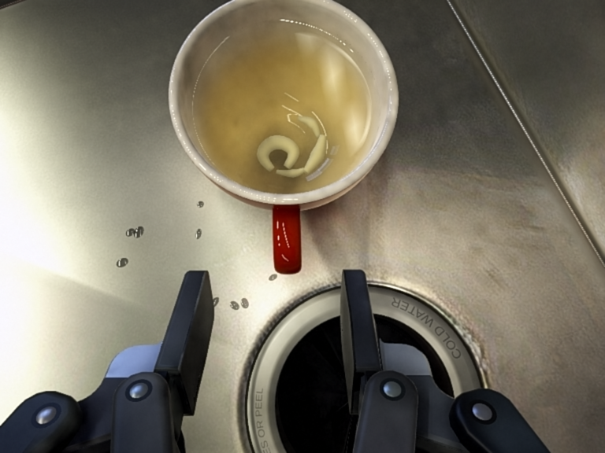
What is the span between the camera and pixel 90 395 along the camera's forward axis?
0.10 meters

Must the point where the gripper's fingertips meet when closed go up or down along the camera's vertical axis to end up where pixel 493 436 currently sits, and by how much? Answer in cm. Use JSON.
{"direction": "down", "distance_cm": 2.3}

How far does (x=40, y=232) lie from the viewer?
23.0 centimetres

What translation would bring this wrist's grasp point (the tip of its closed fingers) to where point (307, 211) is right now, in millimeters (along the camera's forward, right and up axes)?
(91, 11, 28)

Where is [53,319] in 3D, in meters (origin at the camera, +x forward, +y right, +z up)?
(0.221, -0.125, -0.047)

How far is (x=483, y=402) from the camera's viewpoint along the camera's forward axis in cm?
9.6

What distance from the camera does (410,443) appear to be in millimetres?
89

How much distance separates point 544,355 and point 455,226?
0.07 metres

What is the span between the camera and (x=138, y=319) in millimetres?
222

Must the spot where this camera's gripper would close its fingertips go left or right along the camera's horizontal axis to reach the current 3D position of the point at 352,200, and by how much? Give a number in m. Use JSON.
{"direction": "right", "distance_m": 0.035}

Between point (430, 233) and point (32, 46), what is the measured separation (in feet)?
0.80

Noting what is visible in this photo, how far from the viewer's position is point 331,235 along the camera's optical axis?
0.23m

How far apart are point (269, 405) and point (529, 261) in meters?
0.15

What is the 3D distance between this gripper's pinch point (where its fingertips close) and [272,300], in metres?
0.08

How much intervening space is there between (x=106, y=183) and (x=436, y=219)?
0.18 metres

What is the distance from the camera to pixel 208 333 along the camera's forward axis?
13.8 centimetres

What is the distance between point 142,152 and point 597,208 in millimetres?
230

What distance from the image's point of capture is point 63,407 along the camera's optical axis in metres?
0.10

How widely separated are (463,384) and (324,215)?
11.0 cm

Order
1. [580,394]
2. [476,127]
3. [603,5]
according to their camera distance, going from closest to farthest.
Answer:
[603,5] < [580,394] < [476,127]

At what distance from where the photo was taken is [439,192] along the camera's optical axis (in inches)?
9.20

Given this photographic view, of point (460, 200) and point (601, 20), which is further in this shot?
point (460, 200)

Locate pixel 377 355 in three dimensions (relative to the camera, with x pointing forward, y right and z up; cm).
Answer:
(10.9, 1.9, -3.2)

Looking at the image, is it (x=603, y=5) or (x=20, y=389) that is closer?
(x=603, y=5)

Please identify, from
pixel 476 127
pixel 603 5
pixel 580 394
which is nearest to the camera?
pixel 603 5

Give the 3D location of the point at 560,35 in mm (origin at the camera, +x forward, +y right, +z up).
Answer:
(188, 110, 81)
